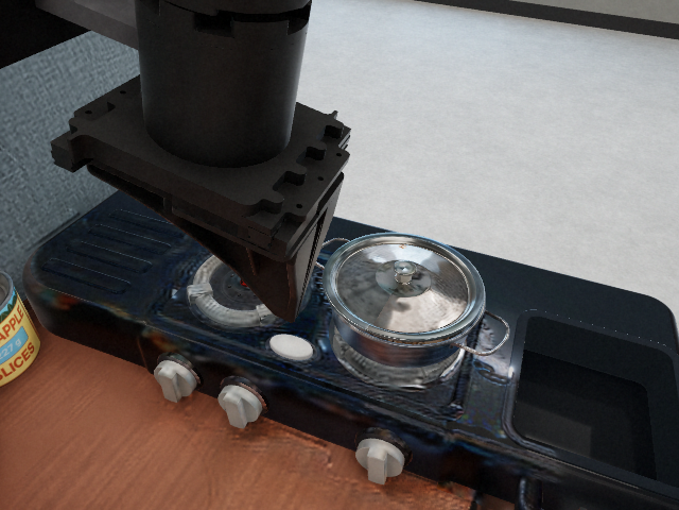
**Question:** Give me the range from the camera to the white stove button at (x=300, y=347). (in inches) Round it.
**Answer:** 12 in

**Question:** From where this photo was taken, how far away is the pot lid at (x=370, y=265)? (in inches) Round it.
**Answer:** 12 in

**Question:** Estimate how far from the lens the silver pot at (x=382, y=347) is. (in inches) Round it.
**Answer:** 11 in

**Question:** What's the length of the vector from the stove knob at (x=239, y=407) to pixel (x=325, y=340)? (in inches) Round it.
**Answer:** 3 in

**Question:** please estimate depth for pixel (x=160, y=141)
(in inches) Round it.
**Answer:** 7 in

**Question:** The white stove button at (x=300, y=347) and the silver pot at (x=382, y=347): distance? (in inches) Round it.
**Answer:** 2 in

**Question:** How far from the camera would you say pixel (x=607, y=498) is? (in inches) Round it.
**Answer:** 10 in

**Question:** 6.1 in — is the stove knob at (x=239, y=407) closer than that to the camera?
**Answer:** no

